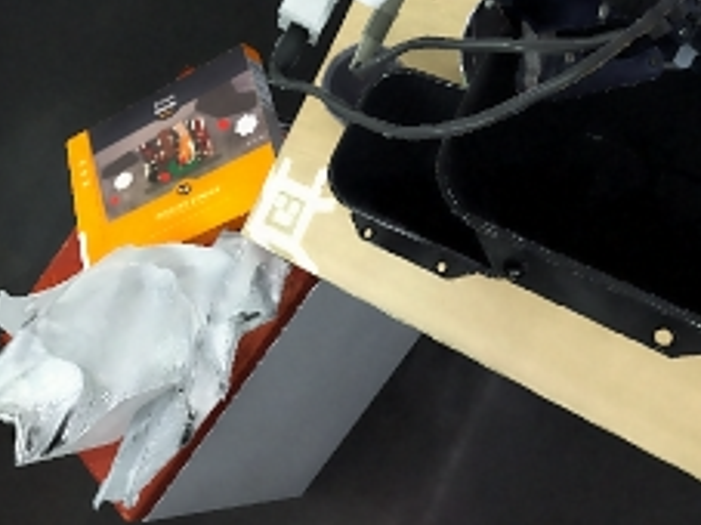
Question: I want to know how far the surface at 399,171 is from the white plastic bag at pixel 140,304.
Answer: 349 mm

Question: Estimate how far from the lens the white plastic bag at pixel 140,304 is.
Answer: 888 mm

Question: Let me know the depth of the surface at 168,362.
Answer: 925 mm

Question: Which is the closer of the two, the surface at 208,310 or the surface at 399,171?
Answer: the surface at 399,171

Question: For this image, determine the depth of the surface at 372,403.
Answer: 1570 mm

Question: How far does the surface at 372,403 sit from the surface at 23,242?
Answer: 1081 mm

